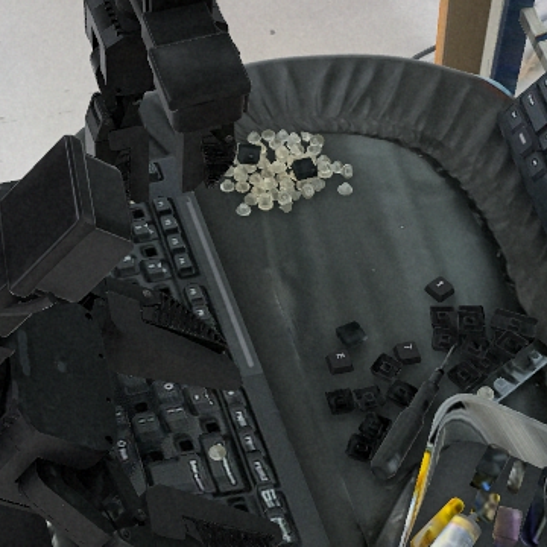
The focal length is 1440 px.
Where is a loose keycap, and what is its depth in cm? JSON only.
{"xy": [515, 319], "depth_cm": 98.8}
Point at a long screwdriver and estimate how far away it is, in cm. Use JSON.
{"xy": [412, 418], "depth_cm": 92.4}
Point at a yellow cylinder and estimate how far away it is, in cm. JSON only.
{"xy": [427, 540], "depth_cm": 87.3}
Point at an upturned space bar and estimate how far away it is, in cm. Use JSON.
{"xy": [515, 376], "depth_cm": 96.3}
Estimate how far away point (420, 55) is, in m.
1.771
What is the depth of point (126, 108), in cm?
92.6
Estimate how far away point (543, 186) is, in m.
1.047
